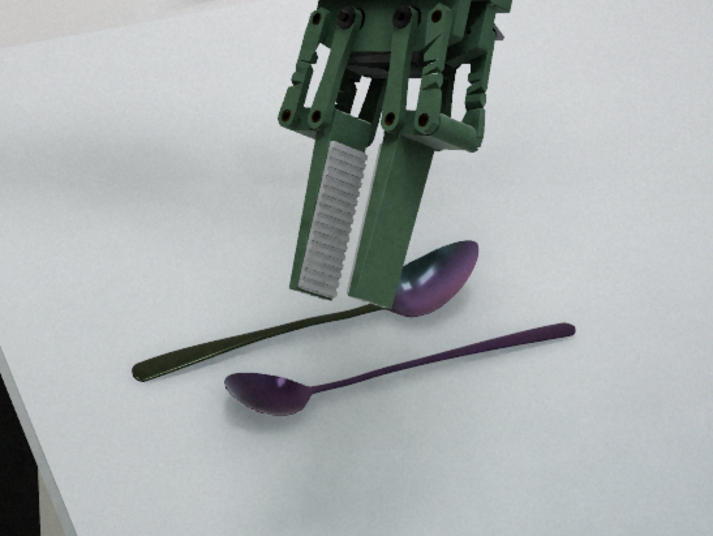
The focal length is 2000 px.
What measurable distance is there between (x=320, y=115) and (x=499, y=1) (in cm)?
9.4

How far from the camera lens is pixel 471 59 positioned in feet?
2.859

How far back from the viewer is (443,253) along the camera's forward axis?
1114 mm

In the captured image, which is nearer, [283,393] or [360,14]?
[360,14]

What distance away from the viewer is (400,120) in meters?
0.854

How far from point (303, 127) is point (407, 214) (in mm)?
70

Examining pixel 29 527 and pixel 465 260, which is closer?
pixel 465 260

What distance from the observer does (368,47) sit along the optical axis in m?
0.884

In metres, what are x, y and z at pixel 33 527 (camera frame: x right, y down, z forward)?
(-0.238, 0.191, 1.471)

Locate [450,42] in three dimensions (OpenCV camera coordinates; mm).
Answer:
(40, -96, 856)

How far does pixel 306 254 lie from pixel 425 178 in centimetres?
6.2

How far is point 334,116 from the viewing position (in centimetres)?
88.9

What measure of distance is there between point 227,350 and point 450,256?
139mm

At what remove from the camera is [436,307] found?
1096 millimetres

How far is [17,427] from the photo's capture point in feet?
4.562

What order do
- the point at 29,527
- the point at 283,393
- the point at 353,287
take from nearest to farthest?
the point at 353,287 → the point at 283,393 → the point at 29,527

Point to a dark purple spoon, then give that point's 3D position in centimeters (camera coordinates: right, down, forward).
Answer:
[260, 399], at (-5.0, 6.9, 104.4)

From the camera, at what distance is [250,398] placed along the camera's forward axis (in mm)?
1041
